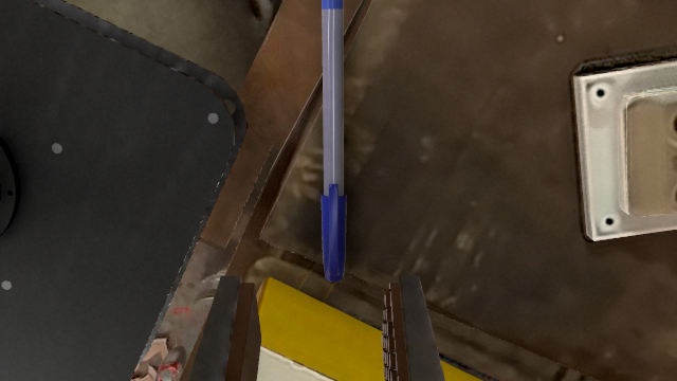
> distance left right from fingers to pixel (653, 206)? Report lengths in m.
0.118 metres right.
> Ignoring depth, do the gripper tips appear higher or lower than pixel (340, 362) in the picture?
Higher.
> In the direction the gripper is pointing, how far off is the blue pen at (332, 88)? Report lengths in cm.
About 10.8 centimetres.
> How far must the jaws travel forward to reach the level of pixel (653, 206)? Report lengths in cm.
About 7.8 centimetres.
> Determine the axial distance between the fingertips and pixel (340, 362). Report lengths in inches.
About 1.8 inches.
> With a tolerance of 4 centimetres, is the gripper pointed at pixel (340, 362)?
No.
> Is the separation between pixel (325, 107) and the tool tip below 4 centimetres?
No.
